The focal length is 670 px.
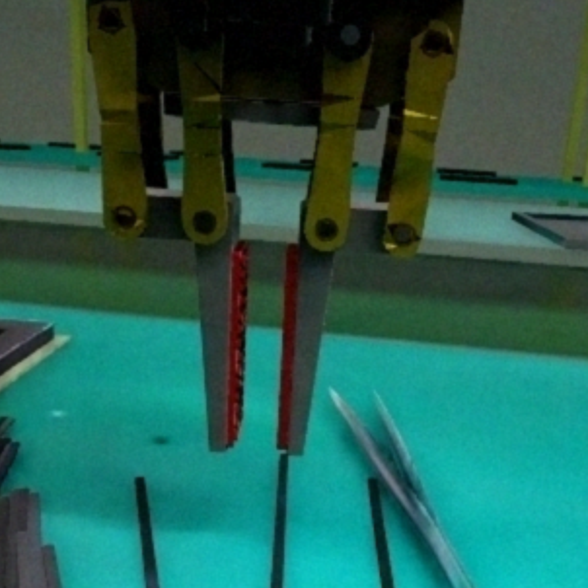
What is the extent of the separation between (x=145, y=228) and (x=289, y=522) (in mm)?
104

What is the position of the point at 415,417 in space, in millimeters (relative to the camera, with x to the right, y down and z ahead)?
(56, 57, 302)

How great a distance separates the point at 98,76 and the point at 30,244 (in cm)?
60.7

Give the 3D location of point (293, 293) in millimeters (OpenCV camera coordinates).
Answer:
(0, 0, 179)

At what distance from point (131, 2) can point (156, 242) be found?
2.073ft

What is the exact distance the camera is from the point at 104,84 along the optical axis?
0.535 feet

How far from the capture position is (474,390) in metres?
0.34

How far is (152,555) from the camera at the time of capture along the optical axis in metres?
0.19

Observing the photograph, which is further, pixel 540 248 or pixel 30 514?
pixel 540 248

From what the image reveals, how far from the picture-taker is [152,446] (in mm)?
261

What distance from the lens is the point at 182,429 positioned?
278mm

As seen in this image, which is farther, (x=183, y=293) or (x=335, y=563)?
(x=183, y=293)

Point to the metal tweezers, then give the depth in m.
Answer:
(390, 477), 0.228 m

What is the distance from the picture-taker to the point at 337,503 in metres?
0.23

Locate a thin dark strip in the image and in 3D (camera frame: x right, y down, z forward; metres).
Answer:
(279, 522), at (-0.005, 0.072, 0.208)

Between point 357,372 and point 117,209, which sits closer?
point 117,209

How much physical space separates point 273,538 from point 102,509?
5.7 cm

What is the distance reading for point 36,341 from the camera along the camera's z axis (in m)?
0.36

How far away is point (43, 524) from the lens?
0.20 meters
